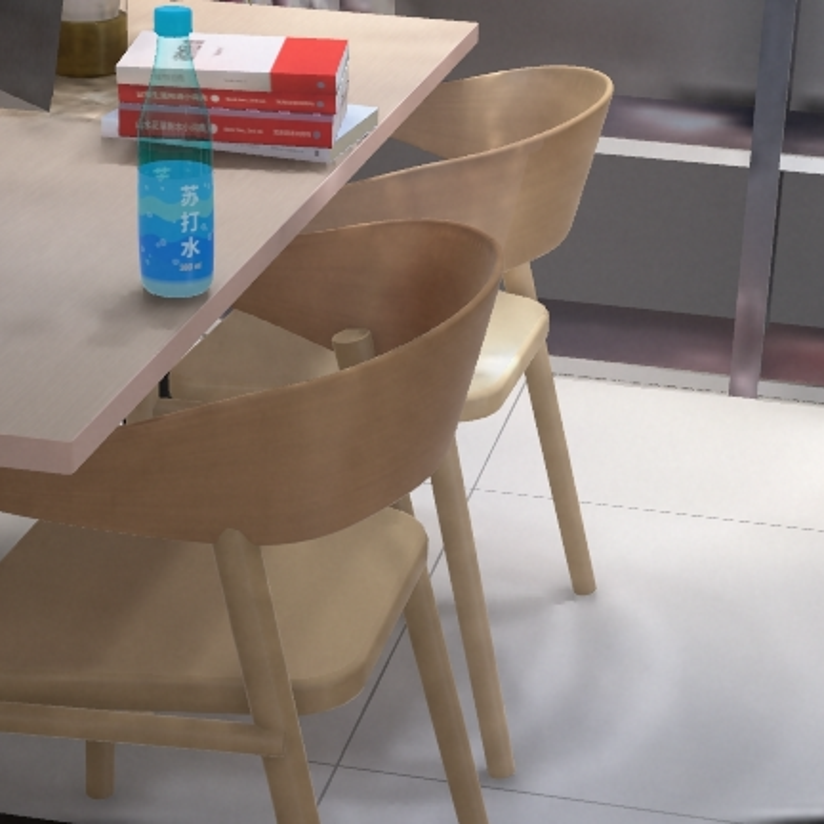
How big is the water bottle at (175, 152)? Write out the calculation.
Actual span ≈ 20.4 cm
Endpoints: (175, 38), (175, 297)
Span in the image = 297 - 38 = 259 px
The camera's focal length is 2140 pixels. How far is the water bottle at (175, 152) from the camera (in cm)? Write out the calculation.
Depth = focal length * actual span / span in the image = 2140 * 20.4 / 259 = 168.6 cm
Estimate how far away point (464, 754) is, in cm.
224.0
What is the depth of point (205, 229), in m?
1.699
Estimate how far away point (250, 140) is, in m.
2.067
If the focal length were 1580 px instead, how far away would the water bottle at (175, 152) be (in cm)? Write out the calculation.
Depth = focal length * actual span / span in the image = 1580 * 20.4 / 259 = 124.4 cm
